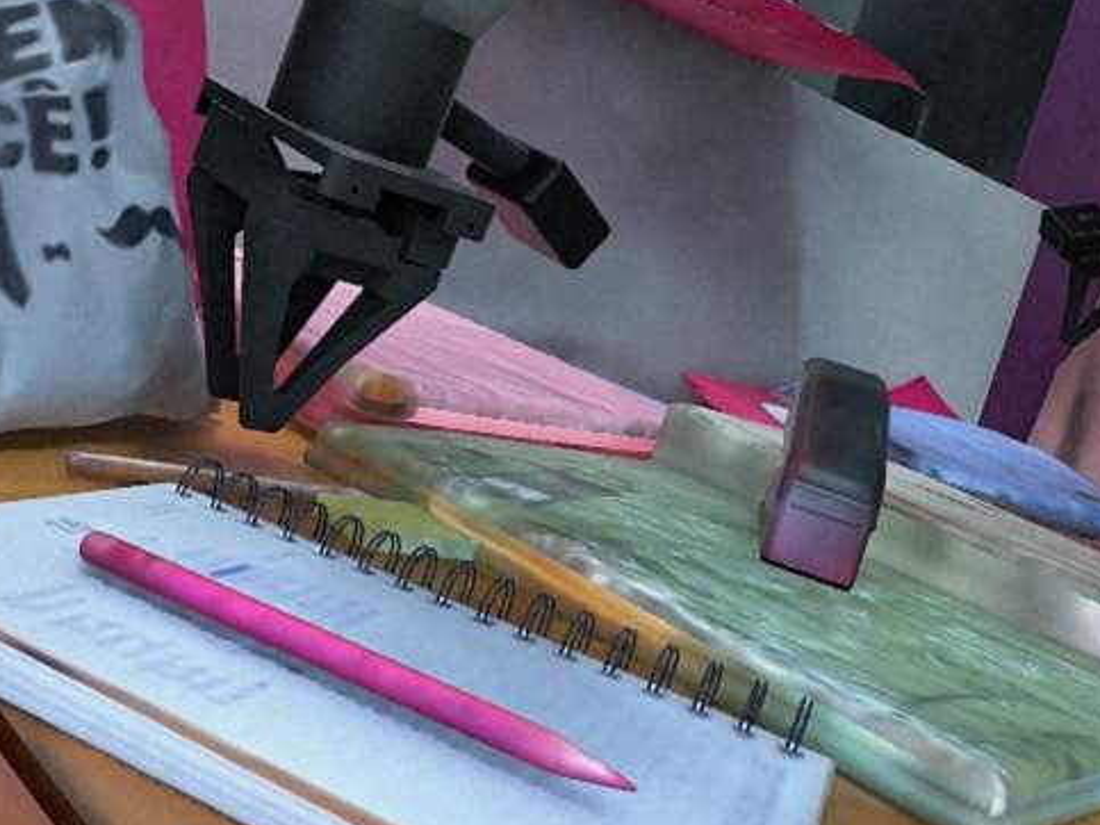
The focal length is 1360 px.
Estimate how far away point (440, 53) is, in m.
0.425
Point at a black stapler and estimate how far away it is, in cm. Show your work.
Location: (821, 447)
Endpoints: (783, 459), (883, 490)
Span in pixels = √((883 - 783)² + (490 - 459)²) = 105 px
Actual span ≈ 3.8 cm
Distance = focal length × actual span / span in pixels = 1360 × 3.8 / 105 = 49.2 cm
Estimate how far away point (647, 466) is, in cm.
69.8
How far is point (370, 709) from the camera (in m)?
0.291
